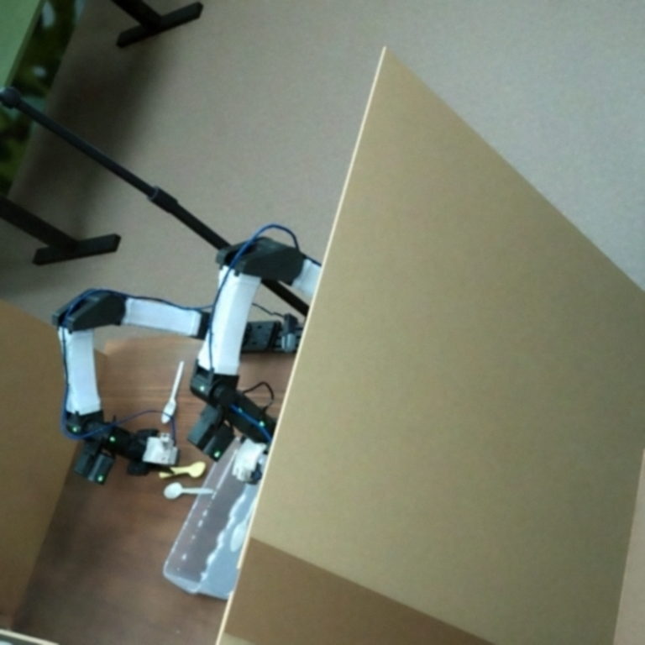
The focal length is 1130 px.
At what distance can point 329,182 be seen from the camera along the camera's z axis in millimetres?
3921

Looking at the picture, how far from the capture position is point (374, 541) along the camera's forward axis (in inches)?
51.99

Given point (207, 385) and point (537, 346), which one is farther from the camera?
point (207, 385)

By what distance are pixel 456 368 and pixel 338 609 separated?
36.0cm

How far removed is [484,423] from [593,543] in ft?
1.06

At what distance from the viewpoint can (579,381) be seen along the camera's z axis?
167.4cm

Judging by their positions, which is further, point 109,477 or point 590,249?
point 109,477

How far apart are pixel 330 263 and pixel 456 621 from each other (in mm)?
490

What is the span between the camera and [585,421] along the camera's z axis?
5.506 feet

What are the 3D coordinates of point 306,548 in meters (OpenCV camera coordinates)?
(-0.017, 0.249, 1.240)

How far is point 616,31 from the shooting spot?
3315 mm

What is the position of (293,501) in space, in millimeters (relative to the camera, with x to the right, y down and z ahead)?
(-32, 196, 1230)

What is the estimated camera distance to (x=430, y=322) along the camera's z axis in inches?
56.08

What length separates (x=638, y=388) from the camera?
5.908ft

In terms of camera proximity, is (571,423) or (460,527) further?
(571,423)

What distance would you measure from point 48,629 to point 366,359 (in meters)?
1.62

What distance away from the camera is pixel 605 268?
1.75 meters

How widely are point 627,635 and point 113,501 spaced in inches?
54.22

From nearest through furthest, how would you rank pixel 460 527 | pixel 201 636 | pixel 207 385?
pixel 460 527, pixel 207 385, pixel 201 636

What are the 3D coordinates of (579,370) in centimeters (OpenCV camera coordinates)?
(38.1, 7.2, 167.4)

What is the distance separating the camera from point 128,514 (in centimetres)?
261.9

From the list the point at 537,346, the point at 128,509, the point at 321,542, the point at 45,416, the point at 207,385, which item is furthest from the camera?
the point at 45,416

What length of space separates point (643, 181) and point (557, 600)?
169.0 cm
